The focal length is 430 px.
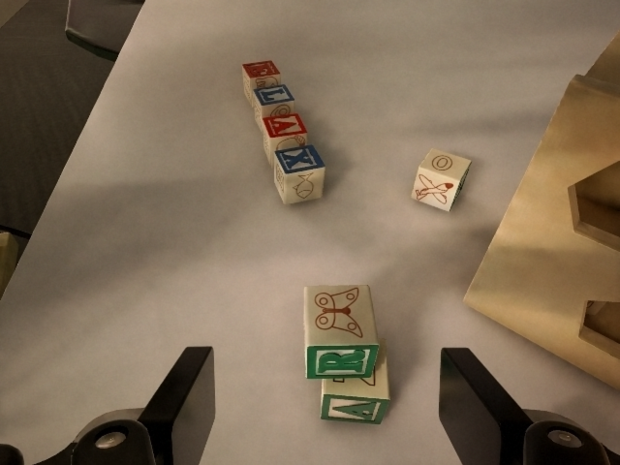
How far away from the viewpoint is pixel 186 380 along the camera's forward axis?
0.315 ft

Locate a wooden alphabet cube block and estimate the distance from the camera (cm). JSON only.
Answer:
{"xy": [351, 316], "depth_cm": 18.0}

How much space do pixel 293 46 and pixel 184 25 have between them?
15.3 centimetres

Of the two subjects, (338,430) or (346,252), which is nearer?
(338,430)

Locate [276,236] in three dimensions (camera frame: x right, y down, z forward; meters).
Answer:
(-0.023, 0.003, 0.295)

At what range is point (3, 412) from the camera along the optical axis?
0.209m

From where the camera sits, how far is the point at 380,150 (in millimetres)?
369

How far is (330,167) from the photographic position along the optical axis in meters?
0.351

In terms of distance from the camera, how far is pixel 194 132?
382 millimetres

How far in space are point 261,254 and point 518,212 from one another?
157mm

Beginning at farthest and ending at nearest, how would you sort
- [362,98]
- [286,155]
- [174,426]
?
[362,98], [286,155], [174,426]

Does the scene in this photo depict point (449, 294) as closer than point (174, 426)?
No

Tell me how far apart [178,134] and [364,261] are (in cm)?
21.0

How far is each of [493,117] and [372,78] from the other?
0.433 ft

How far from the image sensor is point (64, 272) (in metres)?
0.269

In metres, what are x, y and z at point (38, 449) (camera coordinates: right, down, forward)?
(-0.126, 0.100, 0.198)

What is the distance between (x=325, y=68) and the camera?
0.475m

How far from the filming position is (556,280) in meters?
0.209
